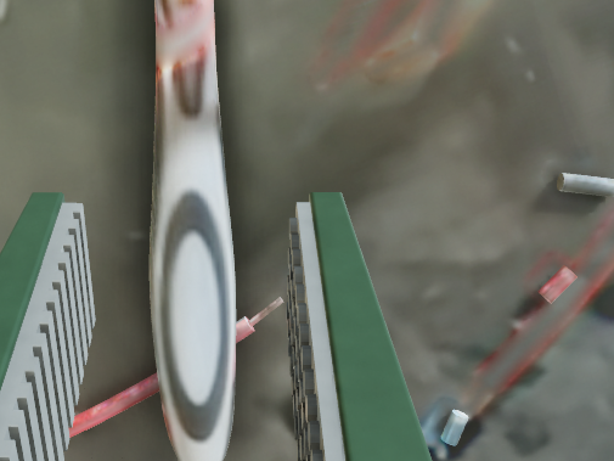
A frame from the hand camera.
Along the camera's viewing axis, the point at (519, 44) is 17.1 centimeters out.
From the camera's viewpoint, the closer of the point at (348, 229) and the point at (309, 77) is the point at (348, 229).
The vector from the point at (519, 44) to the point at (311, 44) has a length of 4.0 centimeters.
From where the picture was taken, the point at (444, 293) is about 18.1 centimeters away.
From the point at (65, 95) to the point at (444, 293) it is 8.5 centimeters.
